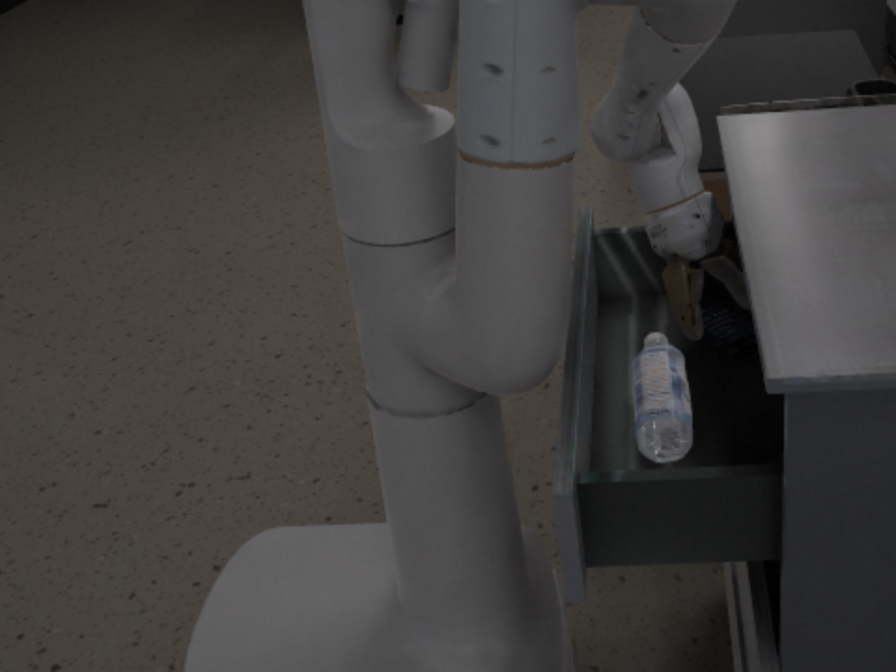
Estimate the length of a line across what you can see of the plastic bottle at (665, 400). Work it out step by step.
Physical size ~ 6.3 cm
Edges: (632, 402), (690, 399)
Apparent size = sqrt((690 - 632)**2 + (402 - 399)**2) = 58 px
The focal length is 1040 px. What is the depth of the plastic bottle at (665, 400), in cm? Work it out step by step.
Depth = focal length * physical size / apparent size = 1040 * 6.3 / 58 = 113.0 cm
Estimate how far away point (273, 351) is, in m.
2.61
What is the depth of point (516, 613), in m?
1.40
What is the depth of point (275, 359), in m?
2.58
